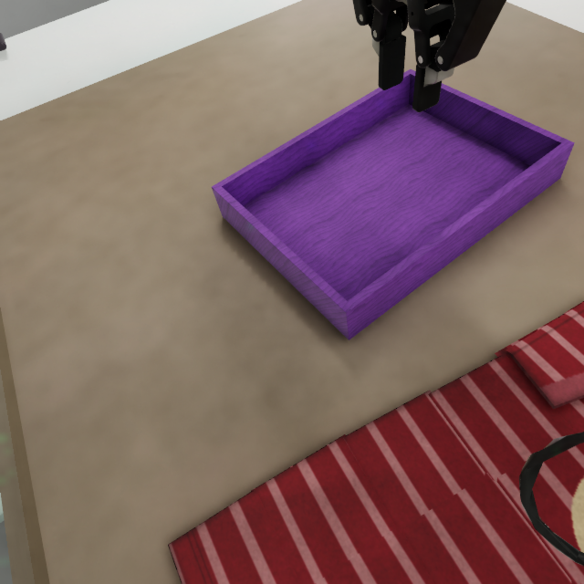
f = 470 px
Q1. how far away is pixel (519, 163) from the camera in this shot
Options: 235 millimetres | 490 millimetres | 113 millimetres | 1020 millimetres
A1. 490 millimetres

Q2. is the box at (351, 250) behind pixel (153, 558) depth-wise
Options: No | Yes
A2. Yes

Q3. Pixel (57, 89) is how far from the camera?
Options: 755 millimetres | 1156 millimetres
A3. 755 millimetres

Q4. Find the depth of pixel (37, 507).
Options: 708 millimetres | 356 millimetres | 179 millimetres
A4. 356 millimetres

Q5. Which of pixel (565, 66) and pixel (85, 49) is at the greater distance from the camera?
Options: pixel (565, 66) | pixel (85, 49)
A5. pixel (85, 49)

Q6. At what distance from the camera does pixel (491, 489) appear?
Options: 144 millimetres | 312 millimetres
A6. 312 millimetres

